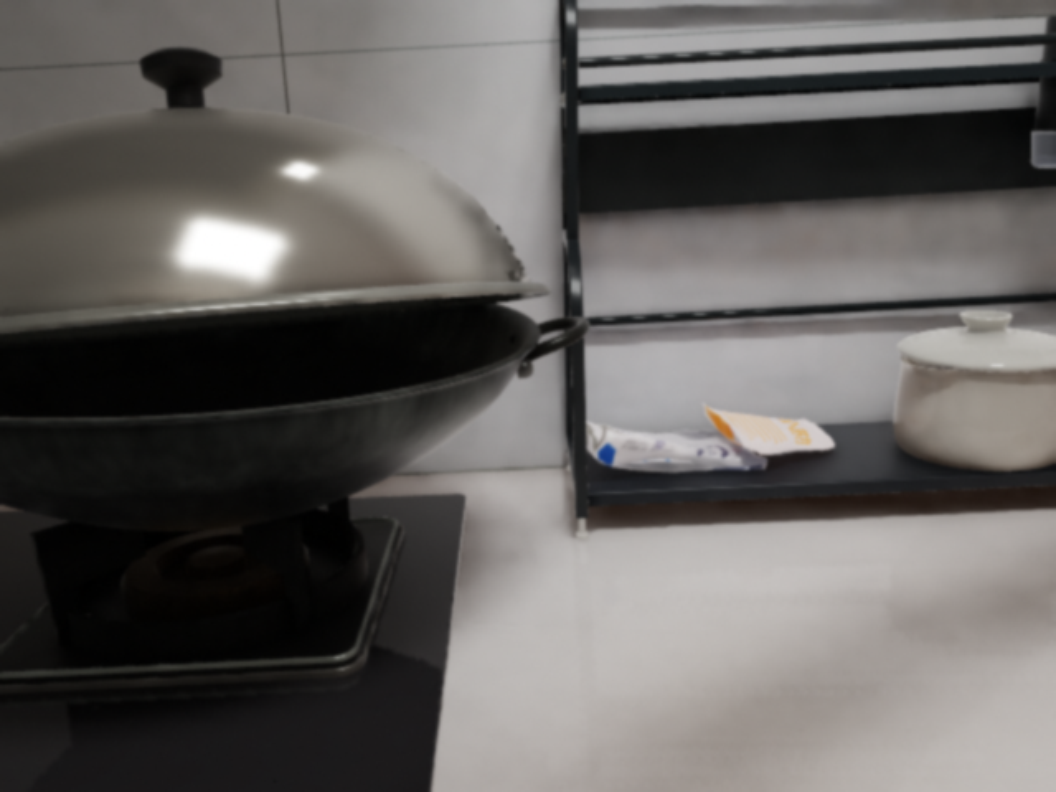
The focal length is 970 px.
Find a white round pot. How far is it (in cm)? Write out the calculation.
Pixel: (938, 423)
Edges: (971, 468), (981, 371)
Apparent size = √((981 − 971)² + (468 − 371)²) = 98 px
Actual size ≈ 7.8 cm
Distance = focal length × actual size ÷ apparent size = 970 × 7.8 ÷ 98 = 77.2 cm
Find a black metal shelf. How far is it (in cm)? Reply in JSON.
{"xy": [796, 150], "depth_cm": 84.6}
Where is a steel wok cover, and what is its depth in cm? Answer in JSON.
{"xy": [180, 226], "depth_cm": 41.9}
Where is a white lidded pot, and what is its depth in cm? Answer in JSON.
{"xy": [987, 350], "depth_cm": 75.1}
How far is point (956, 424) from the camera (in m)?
0.76
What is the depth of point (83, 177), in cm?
43.0
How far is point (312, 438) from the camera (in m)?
0.46
